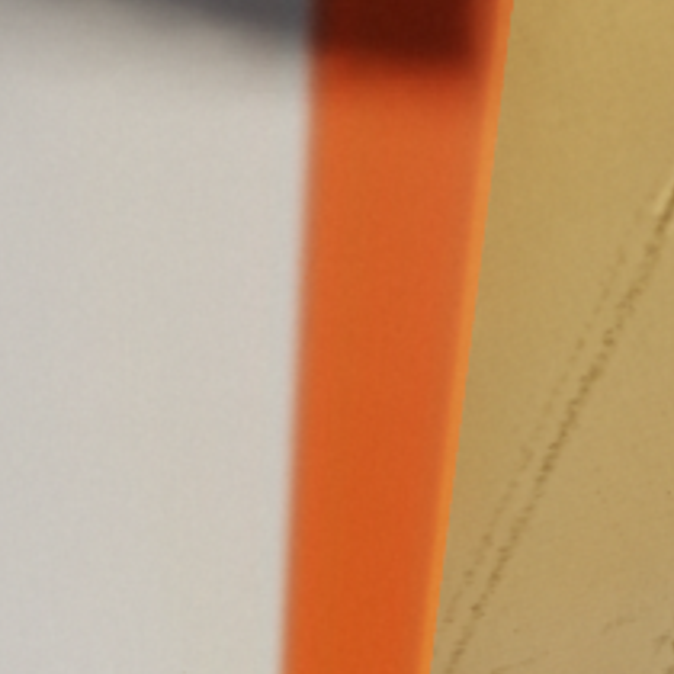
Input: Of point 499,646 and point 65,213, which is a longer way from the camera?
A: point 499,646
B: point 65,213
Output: A: point 499,646
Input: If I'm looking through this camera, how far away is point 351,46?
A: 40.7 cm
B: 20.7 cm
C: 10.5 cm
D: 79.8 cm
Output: C: 10.5 cm
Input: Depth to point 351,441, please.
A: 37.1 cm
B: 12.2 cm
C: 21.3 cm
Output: B: 12.2 cm
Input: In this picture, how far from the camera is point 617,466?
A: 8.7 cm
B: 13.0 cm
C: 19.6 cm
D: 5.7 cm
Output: B: 13.0 cm
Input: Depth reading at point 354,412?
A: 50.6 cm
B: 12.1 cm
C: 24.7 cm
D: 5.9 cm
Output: B: 12.1 cm
